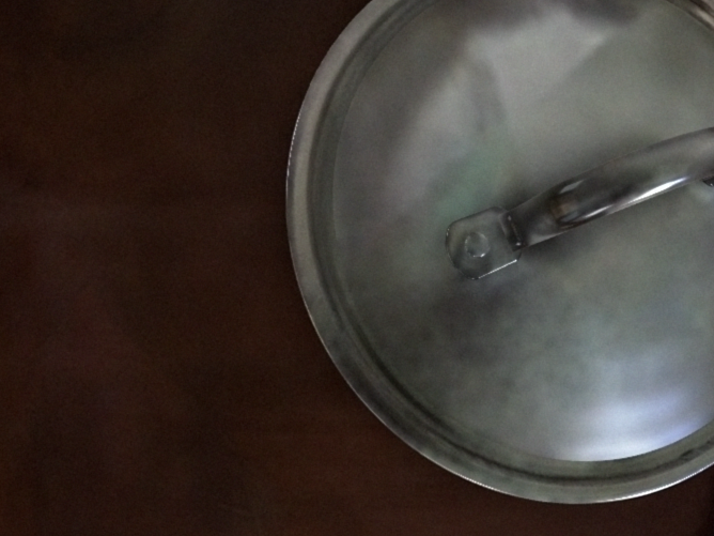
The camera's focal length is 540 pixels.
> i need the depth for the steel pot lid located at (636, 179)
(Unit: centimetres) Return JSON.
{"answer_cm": 10.6}
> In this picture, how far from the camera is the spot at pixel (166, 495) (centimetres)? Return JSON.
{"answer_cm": 20.2}
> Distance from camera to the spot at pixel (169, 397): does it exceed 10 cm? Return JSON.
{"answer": true}
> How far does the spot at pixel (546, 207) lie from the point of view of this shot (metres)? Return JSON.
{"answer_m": 0.122}
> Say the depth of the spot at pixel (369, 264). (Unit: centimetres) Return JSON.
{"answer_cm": 15.8}
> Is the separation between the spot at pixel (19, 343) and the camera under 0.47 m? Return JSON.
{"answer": true}
